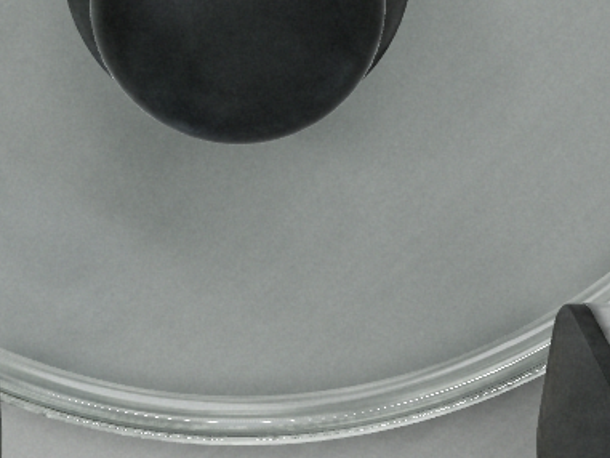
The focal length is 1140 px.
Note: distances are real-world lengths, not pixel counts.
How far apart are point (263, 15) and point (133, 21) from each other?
0.065ft

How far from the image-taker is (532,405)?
289mm

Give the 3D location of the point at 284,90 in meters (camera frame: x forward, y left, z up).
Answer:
(0.176, 0.003, 0.022)

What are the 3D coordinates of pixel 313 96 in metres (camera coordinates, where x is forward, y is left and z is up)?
(0.178, -0.001, 0.021)

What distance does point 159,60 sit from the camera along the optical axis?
0.566 ft

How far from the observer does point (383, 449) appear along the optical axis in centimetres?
29.4

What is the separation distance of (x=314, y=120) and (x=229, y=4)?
0.026 m

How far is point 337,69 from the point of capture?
6.93 inches

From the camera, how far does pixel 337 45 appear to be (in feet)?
0.569

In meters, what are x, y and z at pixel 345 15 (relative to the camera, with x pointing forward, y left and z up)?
(0.171, -0.006, 0.032)

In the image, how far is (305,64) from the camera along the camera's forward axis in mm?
174

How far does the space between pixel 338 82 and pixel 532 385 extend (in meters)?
0.134

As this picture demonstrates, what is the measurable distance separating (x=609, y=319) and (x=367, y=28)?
3.27 inches

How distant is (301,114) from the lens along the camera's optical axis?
180 millimetres

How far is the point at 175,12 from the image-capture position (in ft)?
0.551

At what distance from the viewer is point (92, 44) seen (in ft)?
0.645
